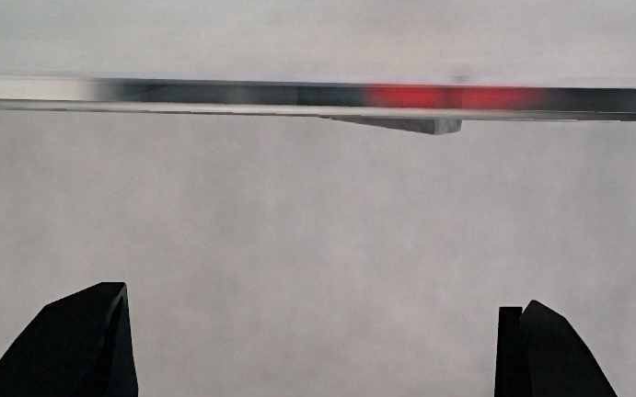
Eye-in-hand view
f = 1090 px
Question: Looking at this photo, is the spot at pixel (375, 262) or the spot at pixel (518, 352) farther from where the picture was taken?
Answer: The spot at pixel (375, 262).

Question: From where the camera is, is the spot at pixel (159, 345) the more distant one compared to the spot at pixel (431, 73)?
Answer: Yes.

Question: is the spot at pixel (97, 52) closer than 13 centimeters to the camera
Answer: No.

